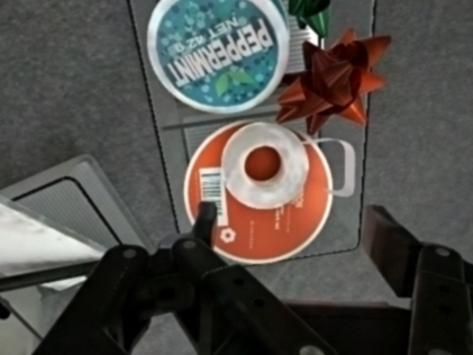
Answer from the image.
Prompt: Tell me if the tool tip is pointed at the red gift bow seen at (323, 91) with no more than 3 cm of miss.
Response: no

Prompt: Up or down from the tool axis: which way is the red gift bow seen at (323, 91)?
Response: Move up.

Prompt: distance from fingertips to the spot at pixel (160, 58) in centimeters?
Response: The gap is 11.0 cm.

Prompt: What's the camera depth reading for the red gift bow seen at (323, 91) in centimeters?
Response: 19.0 cm or so.

